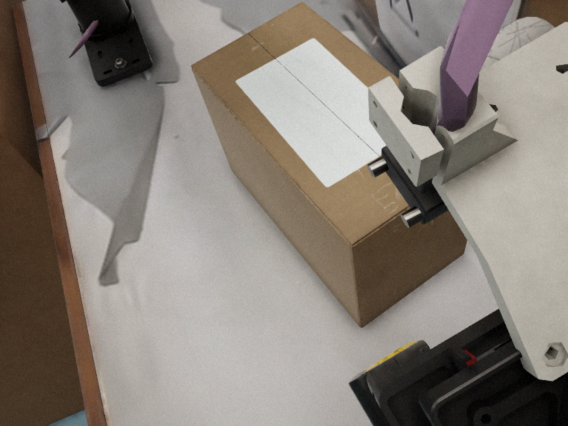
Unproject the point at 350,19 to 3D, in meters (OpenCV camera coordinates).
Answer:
(0.078, -0.228, 0.662)

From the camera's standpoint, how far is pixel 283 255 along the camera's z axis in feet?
1.657

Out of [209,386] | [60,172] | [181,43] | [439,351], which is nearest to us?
[439,351]

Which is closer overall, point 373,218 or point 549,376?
point 549,376

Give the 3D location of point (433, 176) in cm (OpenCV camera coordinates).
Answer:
(3.2, -0.8, 12.1)

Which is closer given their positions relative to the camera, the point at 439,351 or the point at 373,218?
the point at 439,351

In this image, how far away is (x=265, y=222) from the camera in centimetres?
52.7

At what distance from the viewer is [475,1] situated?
0.094 meters

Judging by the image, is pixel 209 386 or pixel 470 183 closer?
pixel 470 183

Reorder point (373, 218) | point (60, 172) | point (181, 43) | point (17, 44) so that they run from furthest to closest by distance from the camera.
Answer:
point (17, 44)
point (181, 43)
point (60, 172)
point (373, 218)

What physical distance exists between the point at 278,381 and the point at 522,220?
351 millimetres

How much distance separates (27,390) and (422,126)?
3.716 ft

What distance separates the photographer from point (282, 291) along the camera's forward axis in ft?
1.595

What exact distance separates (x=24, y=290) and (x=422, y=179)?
812mm

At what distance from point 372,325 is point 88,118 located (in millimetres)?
400

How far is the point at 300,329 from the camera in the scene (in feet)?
1.526

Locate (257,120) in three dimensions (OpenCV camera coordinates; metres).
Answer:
(-0.020, -0.067, 0.407)

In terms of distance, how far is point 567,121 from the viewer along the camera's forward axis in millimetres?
130

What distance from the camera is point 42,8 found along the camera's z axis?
2.533ft

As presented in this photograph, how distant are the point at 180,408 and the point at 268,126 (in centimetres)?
23.2

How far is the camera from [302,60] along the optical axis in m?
0.433

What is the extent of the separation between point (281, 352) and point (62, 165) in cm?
32.6

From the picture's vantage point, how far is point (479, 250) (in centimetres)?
12.5
